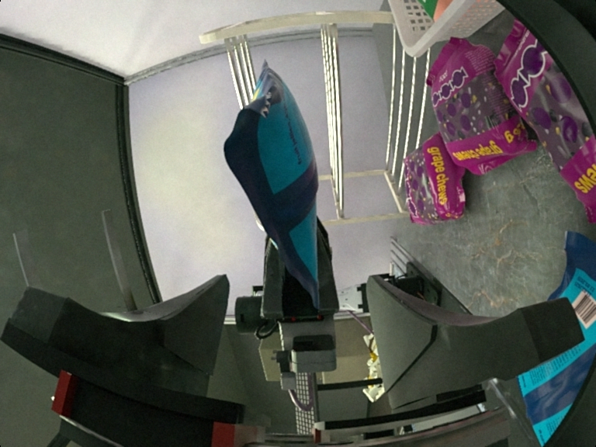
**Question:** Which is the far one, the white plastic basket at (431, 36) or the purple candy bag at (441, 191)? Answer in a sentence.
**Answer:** It would be the purple candy bag.

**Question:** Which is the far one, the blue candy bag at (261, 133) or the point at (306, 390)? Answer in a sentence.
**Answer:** It would be the point at (306, 390).

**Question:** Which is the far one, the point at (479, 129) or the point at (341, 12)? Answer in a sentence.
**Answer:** It would be the point at (341, 12).

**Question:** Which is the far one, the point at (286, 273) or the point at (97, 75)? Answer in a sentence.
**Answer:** It would be the point at (97, 75).

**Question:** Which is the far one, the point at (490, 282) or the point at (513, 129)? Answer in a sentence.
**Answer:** It would be the point at (490, 282).

